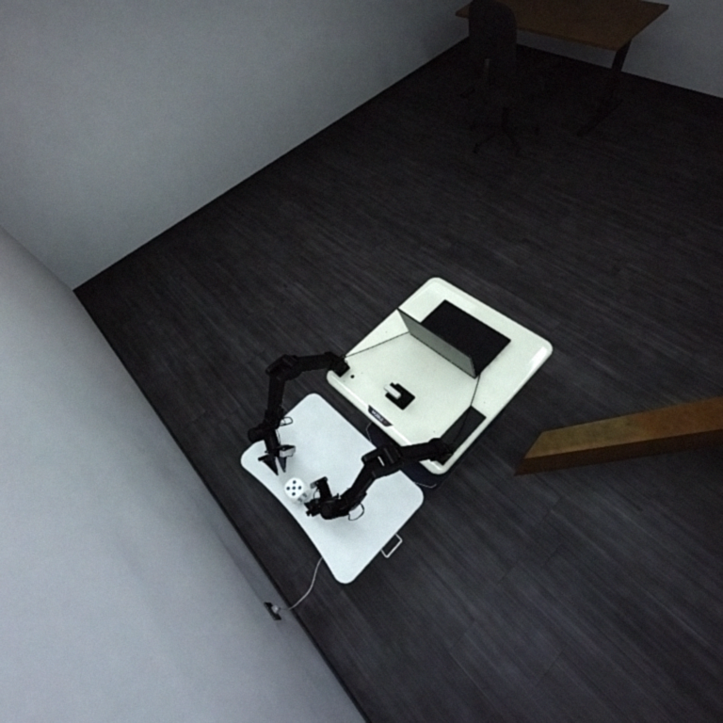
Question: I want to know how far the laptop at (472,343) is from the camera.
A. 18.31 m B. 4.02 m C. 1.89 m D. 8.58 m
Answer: C

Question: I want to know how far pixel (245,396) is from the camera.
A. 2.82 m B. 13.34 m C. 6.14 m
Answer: A

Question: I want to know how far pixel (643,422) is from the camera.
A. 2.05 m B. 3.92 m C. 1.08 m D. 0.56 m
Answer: A

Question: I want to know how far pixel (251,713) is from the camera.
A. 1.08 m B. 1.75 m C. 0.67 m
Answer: A

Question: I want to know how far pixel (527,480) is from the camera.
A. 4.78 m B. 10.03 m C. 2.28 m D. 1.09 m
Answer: C

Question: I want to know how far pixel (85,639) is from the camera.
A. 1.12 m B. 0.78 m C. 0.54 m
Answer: B

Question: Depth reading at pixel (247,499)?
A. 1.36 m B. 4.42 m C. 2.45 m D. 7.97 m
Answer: C

